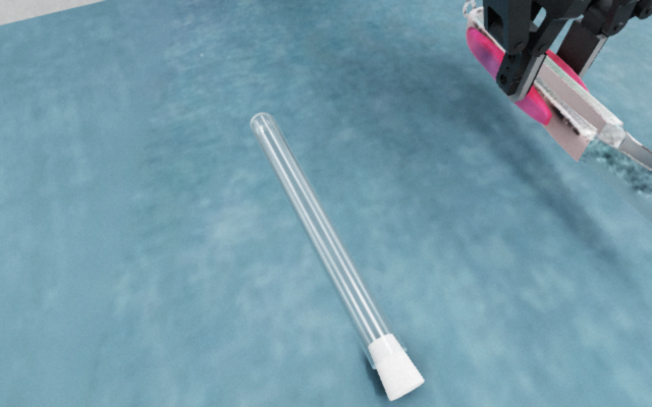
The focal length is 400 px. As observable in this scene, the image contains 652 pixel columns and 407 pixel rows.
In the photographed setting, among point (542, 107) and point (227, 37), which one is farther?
point (227, 37)

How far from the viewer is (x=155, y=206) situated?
277 millimetres

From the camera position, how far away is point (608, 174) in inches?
9.04

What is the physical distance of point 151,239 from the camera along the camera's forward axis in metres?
0.262

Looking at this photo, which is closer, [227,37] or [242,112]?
[242,112]

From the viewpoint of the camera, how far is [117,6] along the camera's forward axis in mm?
423

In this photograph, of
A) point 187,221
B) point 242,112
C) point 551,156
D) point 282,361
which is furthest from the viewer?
point 242,112

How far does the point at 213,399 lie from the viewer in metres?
0.207

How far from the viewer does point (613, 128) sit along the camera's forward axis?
9.14 inches

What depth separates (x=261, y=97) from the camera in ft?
1.103

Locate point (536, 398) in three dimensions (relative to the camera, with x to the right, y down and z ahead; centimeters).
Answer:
(10.7, 9.9, 20.3)

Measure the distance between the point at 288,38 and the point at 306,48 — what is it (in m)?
0.024

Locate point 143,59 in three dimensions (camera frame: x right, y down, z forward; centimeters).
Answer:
(-17.0, -13.4, 37.0)

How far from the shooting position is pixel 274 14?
1.328 feet

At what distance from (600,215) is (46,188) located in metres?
0.383

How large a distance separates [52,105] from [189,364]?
0.863 ft

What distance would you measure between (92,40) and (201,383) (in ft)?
1.153
